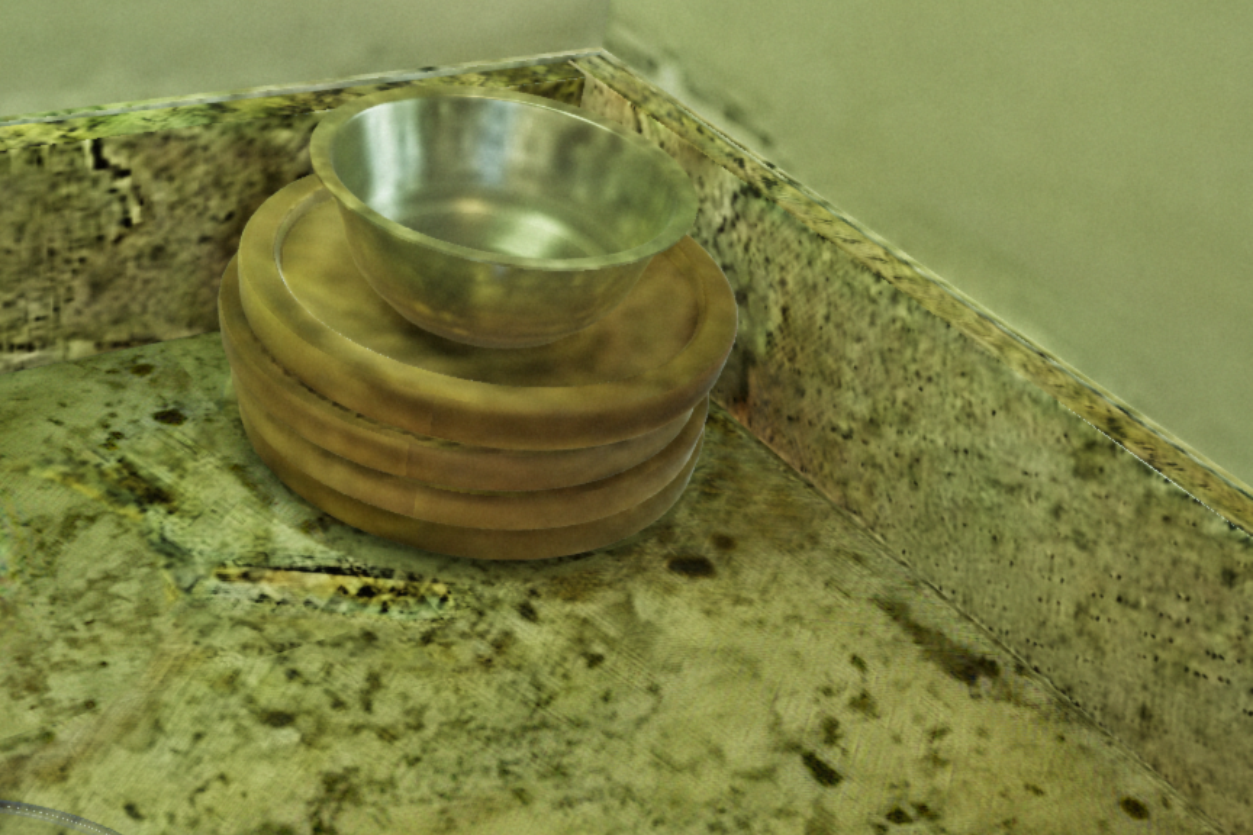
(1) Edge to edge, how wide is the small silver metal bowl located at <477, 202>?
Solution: 12.4 cm
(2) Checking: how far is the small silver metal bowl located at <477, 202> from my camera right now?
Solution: 68.6 cm
